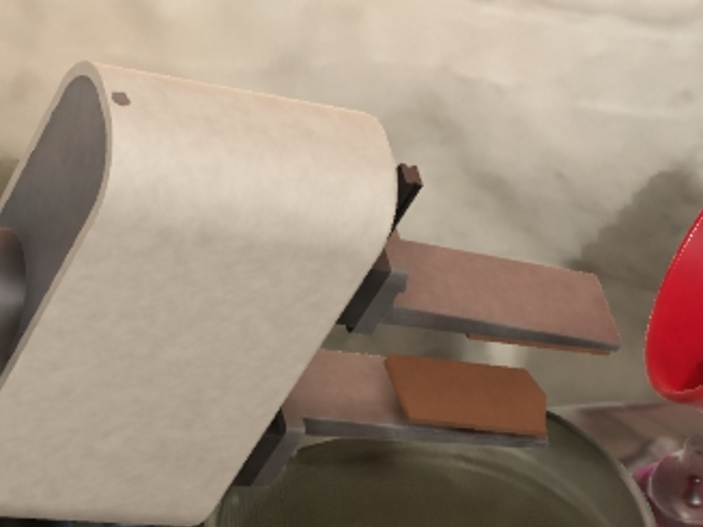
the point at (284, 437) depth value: 84.5 cm
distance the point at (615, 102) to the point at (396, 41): 8.3 cm
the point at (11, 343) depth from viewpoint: 78.6 cm
